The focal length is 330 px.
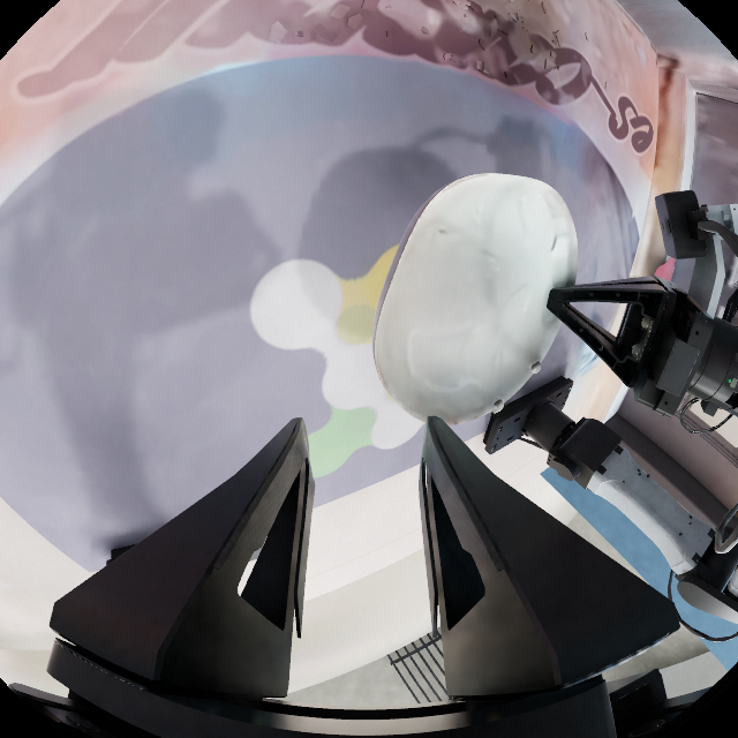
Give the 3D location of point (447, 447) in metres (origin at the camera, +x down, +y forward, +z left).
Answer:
(0.019, 0.076, -0.019)

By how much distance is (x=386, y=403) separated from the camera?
12.88 inches

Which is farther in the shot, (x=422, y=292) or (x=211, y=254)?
(x=211, y=254)

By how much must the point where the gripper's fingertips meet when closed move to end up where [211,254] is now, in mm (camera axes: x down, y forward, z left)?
(-91, 84, 96)

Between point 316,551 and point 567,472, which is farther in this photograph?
point 316,551

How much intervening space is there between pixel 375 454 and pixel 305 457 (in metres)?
0.286

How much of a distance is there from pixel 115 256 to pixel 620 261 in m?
0.661

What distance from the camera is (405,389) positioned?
0.181 m

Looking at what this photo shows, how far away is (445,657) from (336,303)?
224 mm

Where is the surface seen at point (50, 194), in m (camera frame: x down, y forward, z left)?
(-0.101, 0.108, 0.184)

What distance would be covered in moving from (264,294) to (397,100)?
167 mm

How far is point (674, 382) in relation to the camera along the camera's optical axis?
128 millimetres

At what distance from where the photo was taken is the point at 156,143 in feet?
0.424

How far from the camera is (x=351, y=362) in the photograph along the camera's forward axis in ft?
0.916

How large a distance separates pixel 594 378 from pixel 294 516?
29.58 inches

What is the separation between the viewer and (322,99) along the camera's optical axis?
15.8cm

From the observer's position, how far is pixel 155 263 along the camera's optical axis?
16.6 centimetres

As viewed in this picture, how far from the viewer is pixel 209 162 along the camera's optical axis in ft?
0.496

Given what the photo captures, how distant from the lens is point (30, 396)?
0.498 feet

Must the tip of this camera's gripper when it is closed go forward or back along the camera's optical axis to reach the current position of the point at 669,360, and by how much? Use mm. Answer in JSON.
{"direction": "forward", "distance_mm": 29}

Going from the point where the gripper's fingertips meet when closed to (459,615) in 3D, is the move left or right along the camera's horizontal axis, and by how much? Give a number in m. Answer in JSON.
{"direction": "right", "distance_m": 0.025}

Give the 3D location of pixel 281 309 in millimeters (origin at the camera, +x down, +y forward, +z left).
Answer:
(-42, 225, 61)

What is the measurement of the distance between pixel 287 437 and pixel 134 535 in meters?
0.332

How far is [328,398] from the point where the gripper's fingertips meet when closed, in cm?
19.4
